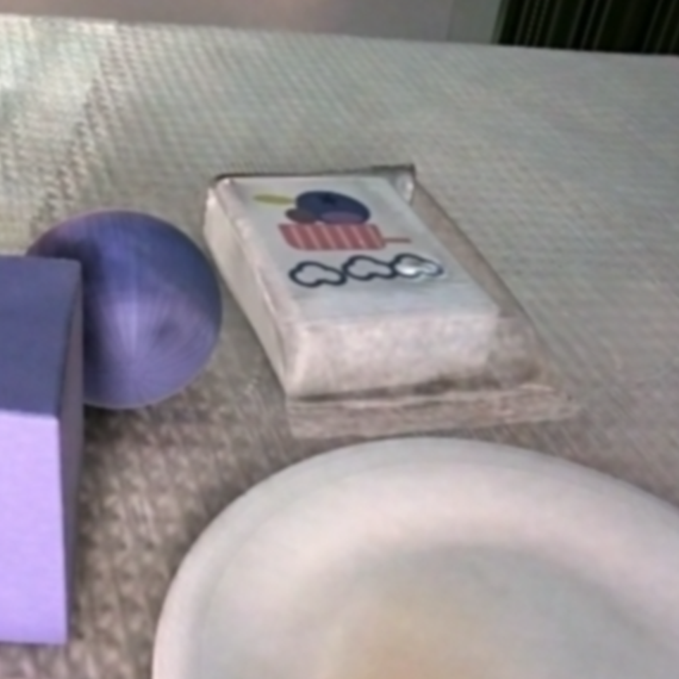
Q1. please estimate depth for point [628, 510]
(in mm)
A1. approximately 292 millimetres

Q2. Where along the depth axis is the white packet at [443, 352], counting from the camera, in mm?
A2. approximately 321 millimetres

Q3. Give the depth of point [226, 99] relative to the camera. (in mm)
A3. approximately 535 millimetres

